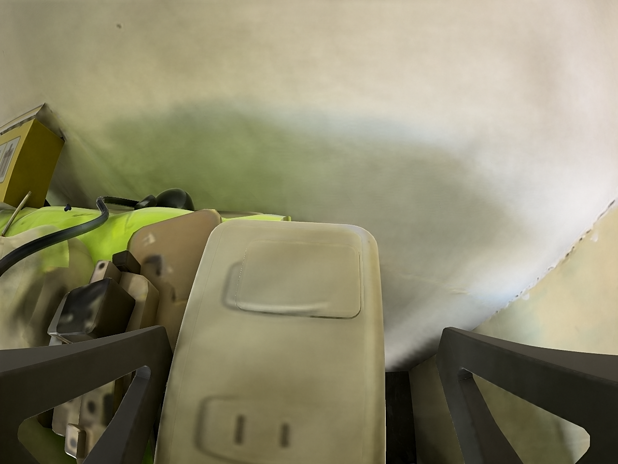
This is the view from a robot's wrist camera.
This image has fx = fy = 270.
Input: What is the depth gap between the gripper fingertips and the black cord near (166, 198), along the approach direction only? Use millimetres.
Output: 143 mm
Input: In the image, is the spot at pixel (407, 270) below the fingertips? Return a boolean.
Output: false
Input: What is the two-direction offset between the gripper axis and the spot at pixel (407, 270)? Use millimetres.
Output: right 145 mm, down 90 mm
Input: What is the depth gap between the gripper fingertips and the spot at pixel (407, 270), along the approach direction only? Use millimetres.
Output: 285 mm
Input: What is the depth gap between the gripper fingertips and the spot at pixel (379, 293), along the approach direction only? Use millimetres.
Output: 11 mm
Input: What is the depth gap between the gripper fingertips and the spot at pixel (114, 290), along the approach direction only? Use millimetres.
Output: 6 mm
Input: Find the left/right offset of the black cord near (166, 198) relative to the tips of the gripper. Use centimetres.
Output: left 12.0 cm
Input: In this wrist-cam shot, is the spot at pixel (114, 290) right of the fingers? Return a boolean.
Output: false
